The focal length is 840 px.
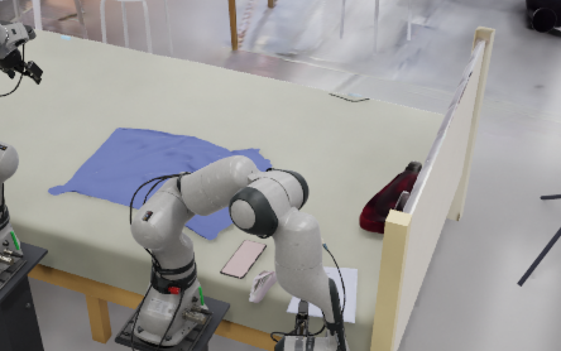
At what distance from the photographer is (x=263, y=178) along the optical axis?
1.91m

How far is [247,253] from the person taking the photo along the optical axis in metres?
2.54

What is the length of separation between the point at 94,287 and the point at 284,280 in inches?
40.37

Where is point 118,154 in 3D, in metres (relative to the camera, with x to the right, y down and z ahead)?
(-0.571, -0.073, 2.954)

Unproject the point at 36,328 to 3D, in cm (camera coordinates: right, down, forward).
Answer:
(-77.5, 48.7, 266.6)

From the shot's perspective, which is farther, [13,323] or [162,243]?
[13,323]

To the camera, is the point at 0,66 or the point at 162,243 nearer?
the point at 162,243

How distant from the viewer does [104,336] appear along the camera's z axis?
287.9cm

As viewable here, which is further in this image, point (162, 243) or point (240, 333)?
point (240, 333)

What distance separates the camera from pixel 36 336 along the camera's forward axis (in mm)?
2677

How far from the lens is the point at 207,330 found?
7.459ft

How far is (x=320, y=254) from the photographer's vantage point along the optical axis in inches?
74.39

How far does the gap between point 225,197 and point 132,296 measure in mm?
861

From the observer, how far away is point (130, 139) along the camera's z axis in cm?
302.0

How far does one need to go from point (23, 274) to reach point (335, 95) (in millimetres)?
1431

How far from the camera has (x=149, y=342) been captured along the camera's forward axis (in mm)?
2213

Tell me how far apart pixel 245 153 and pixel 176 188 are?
89.2 centimetres
